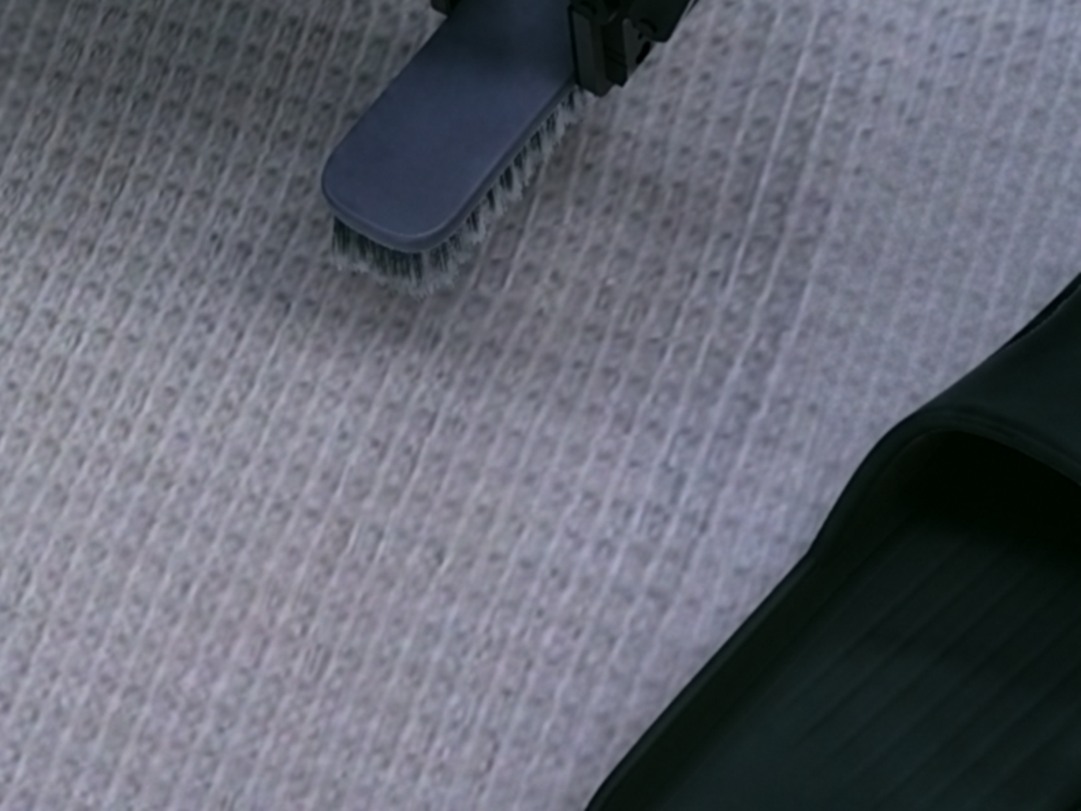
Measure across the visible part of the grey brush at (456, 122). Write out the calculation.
Real size ≈ 4.3 cm
Endpoints: (397, 74), (527, 179)
Size in pixels = √((527 − 397)² + (179 − 74)²) = 167 px
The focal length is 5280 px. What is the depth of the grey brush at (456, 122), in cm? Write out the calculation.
Distance = focal length × real size ÷ size in pixels = 5280 × 4.3 ÷ 167 = 136.0 cm
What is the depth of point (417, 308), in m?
1.357
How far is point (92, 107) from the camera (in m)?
1.402
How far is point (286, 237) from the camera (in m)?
1.373
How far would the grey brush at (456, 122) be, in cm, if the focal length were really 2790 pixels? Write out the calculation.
Distance = focal length × real size ÷ size in pixels = 2790 × 4.3 ÷ 167 = 71.8 cm
